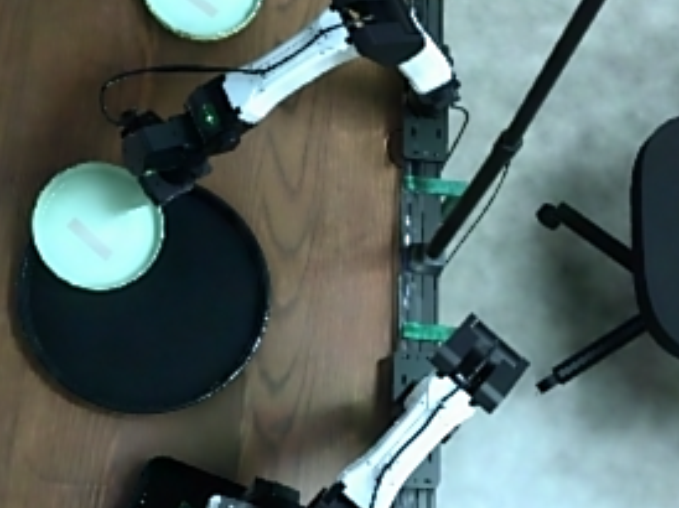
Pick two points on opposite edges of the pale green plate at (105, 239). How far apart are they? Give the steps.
Physical size: about 18.6 cm
Edges: (52, 179), (143, 270)
Apparent size = sqrt((143 - 52)^2 + (270 - 179)^2) = 129 px
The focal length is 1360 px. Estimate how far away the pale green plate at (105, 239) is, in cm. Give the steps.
Depth = focal length * physical size / apparent size = 1360 * 18.6 / 129 = 196.1 cm
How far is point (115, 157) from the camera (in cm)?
204.5
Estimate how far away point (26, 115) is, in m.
2.05
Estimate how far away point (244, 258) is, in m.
2.02
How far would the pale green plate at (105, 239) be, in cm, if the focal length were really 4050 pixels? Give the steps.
Depth = focal length * physical size / apparent size = 4050 * 18.6 / 129 = 584.0 cm
